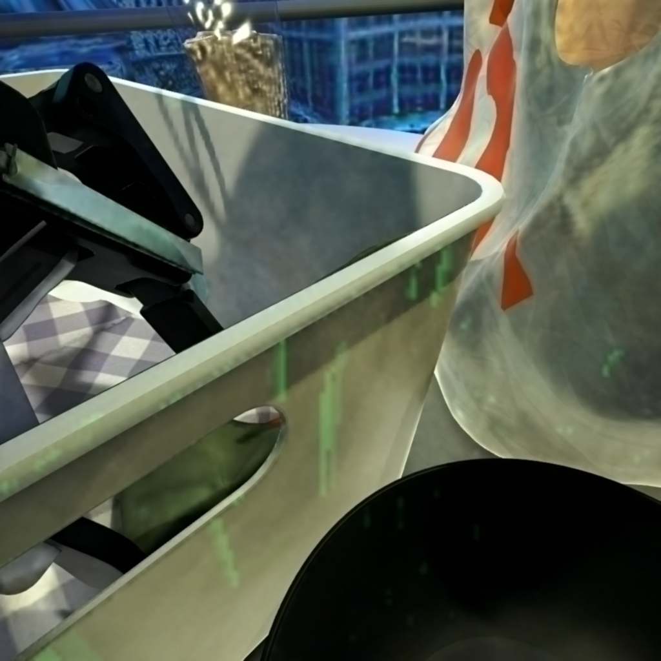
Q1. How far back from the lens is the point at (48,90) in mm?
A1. 134 millimeters

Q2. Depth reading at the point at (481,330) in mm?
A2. 209 millimeters

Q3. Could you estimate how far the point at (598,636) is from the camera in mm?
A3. 182 millimeters

